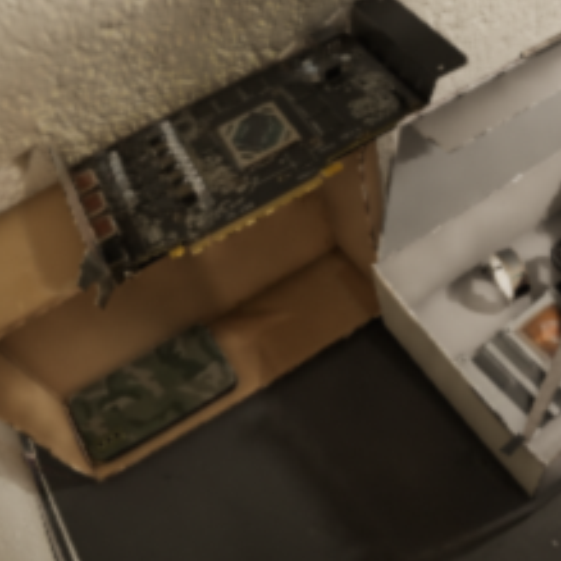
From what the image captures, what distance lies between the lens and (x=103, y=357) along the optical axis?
0.593 meters

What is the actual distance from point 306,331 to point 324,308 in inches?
1.10

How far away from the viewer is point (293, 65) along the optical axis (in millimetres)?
432

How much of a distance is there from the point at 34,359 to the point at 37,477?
0.127m

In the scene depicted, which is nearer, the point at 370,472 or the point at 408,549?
the point at 408,549

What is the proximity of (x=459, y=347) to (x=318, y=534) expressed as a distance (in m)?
0.200

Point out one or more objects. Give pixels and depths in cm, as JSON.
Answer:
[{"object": "graphics card board", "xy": [280, 139], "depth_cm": 39.4}, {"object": "camouflage phone", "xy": [188, 367], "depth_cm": 59.9}, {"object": "box", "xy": [449, 190], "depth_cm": 45.5}]

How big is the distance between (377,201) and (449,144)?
0.154 m

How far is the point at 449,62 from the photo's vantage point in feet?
1.245

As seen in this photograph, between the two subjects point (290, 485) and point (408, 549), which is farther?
point (290, 485)

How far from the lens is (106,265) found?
365 millimetres

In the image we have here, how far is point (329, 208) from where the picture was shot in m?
0.595

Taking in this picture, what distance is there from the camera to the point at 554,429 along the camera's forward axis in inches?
19.78

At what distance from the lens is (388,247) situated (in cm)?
49.3

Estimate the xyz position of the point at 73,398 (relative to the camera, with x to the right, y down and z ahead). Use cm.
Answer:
(-19.7, 11.4, 60.8)

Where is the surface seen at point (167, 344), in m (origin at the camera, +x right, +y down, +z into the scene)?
(-0.105, 0.060, 0.617)

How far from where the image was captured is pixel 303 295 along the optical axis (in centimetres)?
62.5
